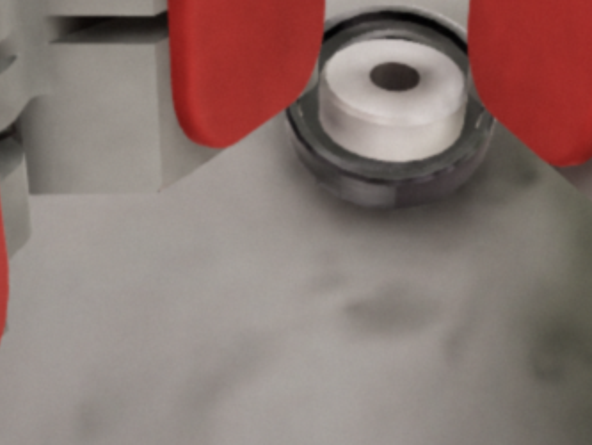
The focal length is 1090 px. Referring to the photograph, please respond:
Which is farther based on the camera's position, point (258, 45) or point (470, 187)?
point (470, 187)

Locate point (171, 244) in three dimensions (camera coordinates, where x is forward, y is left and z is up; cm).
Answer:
(17.0, 1.9, -0.3)

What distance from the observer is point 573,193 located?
171 mm

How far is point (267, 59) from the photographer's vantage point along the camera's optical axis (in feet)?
0.395

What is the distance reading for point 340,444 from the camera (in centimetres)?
15.5

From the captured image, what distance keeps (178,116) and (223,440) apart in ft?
0.203

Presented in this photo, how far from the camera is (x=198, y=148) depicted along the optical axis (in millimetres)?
116

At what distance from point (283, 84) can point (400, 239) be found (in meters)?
0.050

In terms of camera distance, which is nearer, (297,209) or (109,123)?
(109,123)

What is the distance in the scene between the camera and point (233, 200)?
17.3 centimetres

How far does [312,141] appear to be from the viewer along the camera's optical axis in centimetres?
16.6

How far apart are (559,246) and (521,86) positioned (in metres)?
0.054

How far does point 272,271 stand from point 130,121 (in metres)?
0.063

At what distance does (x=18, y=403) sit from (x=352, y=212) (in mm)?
57

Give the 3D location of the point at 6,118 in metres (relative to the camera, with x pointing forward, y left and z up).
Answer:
(0.098, 0.025, 0.009)

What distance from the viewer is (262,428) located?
6.16 inches

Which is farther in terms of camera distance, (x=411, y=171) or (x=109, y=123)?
(x=411, y=171)

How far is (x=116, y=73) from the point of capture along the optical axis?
10.5cm

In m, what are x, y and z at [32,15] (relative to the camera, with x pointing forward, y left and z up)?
(0.102, 0.024, 0.019)

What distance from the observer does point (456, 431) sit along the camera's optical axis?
15.5 cm
